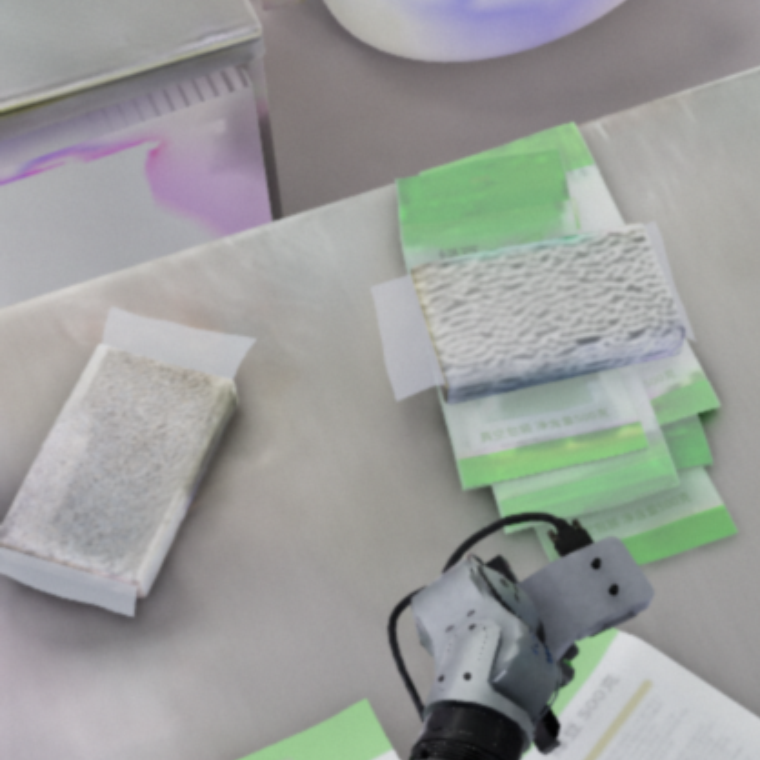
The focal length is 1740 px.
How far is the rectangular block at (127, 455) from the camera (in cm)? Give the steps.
Real size ≈ 10.8 cm
Edge pixels: (54, 420), (197, 488)
Size in the image = √((197 - 54)² + (488 - 420)²) = 158 px
Distance from the camera = focal length · real size / size in the image = 1740 · 10.8 / 158 = 118.9 cm
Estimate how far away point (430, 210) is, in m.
1.341
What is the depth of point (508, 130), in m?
2.417
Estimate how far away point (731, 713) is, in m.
1.145
